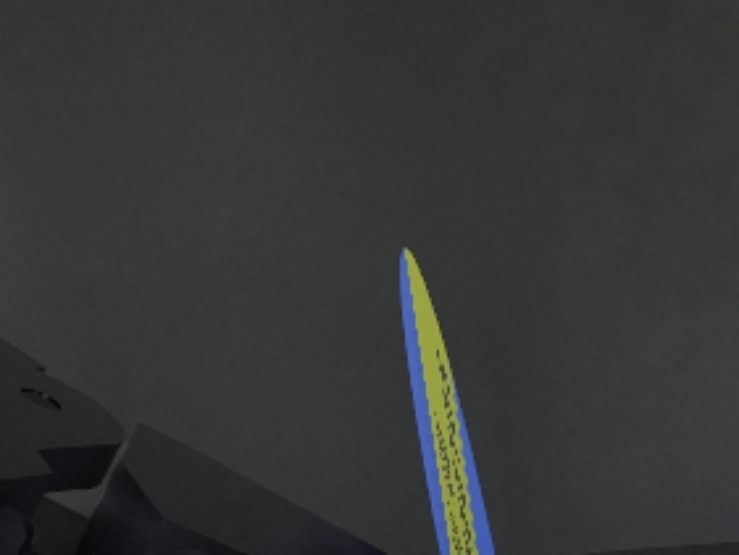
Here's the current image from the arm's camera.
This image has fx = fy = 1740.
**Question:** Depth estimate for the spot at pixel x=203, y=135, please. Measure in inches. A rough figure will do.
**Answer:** 7 in.

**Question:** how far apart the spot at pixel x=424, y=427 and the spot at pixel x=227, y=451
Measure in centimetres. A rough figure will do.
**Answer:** 7 cm.

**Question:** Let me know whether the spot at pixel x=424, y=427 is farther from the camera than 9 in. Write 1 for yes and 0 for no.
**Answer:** 0

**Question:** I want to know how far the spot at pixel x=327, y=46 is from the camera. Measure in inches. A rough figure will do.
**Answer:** 7 in.

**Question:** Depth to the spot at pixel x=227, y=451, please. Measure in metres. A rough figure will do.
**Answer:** 0.20 m.

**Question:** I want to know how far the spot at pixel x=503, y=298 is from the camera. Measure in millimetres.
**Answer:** 182 mm.

